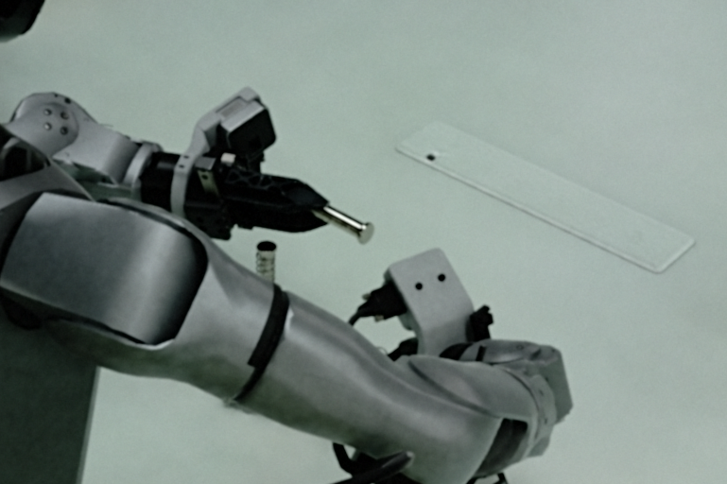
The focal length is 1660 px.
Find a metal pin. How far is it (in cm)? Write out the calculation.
Position in the image: (340, 218)
Edge pixels: (323, 207), (371, 237)
Size in the image = √((371 − 323)² + (237 − 207)²) = 57 px
Actual size ≈ 4.2 cm
Distance = focal length × actual size ÷ size in the image = 1660 × 4.2 ÷ 57 = 122.3 cm
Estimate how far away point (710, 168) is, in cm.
157.3
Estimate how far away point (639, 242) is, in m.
1.463
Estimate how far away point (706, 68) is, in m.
1.725
